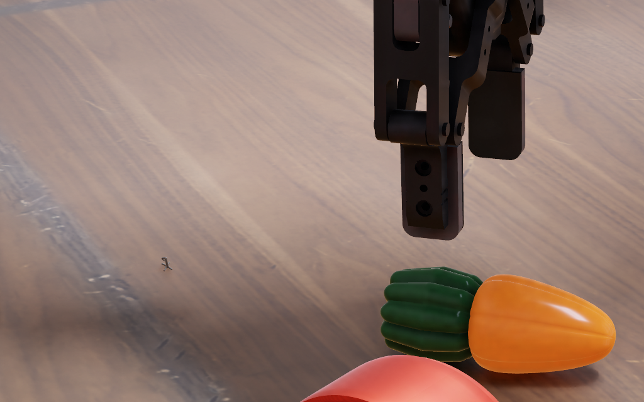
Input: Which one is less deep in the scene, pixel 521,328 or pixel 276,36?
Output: Pixel 521,328
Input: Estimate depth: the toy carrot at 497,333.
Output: 35.5 inches
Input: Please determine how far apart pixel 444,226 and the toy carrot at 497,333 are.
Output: 2.7 inches
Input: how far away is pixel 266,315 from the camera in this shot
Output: 38.7 inches
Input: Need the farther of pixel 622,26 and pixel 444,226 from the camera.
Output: Pixel 622,26
